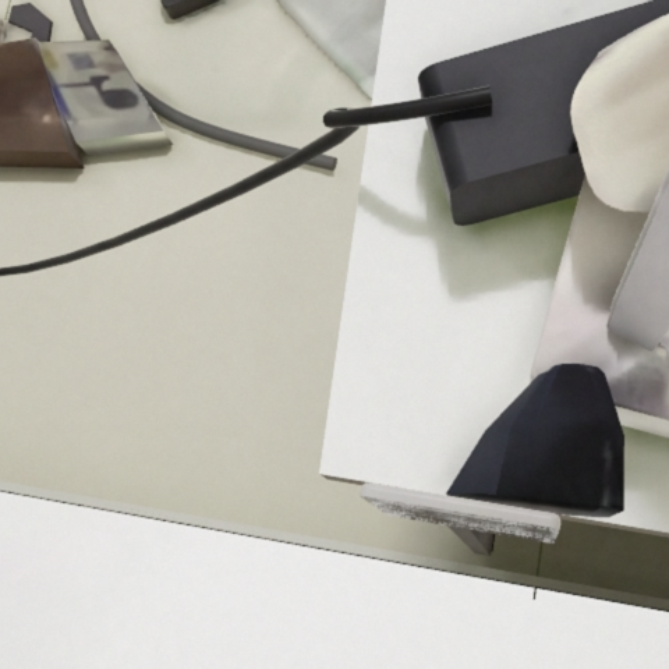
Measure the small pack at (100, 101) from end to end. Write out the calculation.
Physical size ≈ 14.6 cm
Endpoints: (64, 41), (129, 150)
Size in the image = √((129 - 64)² + (150 - 41)²) = 127 px
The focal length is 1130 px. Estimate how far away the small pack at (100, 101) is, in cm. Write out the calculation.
Distance from the camera = focal length × physical size / size in the image = 1130 × 14.6 / 127 = 129.9 cm
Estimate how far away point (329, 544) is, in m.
1.057
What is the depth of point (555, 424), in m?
0.315
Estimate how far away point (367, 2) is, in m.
1.223
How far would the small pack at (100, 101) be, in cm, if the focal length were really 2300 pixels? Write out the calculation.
Distance from the camera = focal length × physical size / size in the image = 2300 × 14.6 / 127 = 264.4 cm
